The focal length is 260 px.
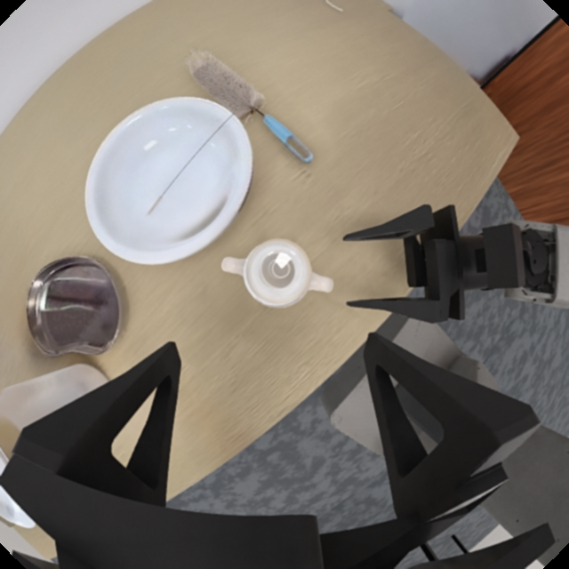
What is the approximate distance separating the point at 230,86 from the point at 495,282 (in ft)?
1.152

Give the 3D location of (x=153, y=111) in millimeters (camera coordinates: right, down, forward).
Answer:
(-155, -204, 240)

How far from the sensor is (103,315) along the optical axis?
28.7cm

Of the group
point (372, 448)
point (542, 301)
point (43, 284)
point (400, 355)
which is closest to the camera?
point (400, 355)

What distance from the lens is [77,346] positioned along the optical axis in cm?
27.8

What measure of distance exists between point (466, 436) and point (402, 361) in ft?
0.119

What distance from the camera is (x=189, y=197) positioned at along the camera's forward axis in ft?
0.956

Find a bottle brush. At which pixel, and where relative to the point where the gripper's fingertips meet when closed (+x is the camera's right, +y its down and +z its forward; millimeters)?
(213, 79), offset (-88, -299, 156)

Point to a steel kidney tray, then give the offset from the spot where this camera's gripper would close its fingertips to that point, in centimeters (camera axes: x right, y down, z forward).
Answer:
(80,320), offset (-27.2, 2.1, 17.2)

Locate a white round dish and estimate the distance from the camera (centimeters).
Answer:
(163, 138), 27.8 centimeters

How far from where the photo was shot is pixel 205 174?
0.293 metres

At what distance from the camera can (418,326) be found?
809 millimetres

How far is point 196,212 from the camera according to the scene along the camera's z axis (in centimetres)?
29.2

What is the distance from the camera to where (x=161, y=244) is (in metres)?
0.269

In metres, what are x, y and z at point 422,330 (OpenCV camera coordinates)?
(0.471, 0.156, 0.810)

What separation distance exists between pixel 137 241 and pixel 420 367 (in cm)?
28.6

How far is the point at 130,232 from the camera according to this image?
26.6cm

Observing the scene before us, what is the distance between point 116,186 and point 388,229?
310mm

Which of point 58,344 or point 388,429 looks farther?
point 58,344

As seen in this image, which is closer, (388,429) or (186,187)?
(388,429)
